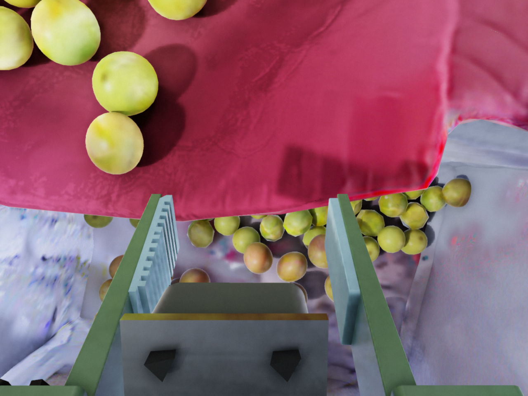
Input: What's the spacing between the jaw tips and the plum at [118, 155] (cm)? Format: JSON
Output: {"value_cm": 9.0}
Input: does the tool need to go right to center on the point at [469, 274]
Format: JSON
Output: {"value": true}
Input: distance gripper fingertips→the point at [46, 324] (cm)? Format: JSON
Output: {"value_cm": 43.2}
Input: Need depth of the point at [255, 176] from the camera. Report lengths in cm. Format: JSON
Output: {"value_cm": 21.9}
